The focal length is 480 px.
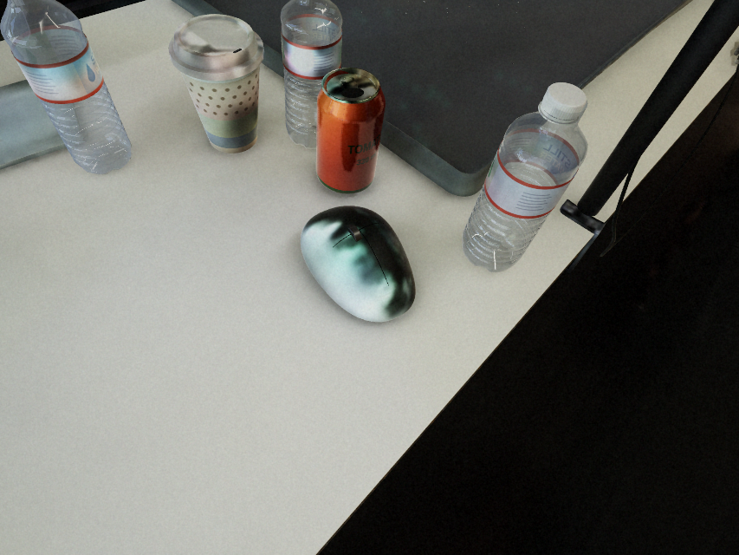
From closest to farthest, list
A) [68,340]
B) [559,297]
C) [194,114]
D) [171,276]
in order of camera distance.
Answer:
1. [68,340]
2. [171,276]
3. [194,114]
4. [559,297]

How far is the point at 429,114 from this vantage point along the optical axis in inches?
24.86

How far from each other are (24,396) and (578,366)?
1227 millimetres

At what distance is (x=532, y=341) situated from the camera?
4.293 feet

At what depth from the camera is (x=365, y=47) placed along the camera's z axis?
27.77 inches

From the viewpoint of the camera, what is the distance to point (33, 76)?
424 mm

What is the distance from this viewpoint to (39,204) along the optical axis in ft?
1.641

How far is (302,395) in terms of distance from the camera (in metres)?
0.412

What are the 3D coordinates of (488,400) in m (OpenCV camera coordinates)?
(0.297, 0.307, 1.204)

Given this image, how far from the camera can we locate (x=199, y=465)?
374 millimetres

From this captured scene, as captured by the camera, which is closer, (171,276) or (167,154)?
(171,276)

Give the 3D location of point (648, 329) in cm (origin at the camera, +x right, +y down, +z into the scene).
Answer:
(79.0, 14.6, 136.3)

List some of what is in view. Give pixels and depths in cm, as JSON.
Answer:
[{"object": "computer mouse", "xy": [343, 268], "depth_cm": 43.2}, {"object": "paper cup", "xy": [230, 115], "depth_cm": 51.3}, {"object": "water bottle", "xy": [76, 107], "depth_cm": 45.5}, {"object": "red drink can", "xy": [338, 114], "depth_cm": 45.1}]

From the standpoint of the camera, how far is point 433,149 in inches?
23.42

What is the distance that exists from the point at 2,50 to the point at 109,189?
1.018 feet

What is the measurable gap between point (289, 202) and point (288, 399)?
0.224 metres

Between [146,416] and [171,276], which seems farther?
[171,276]

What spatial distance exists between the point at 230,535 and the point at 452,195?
40.3 centimetres
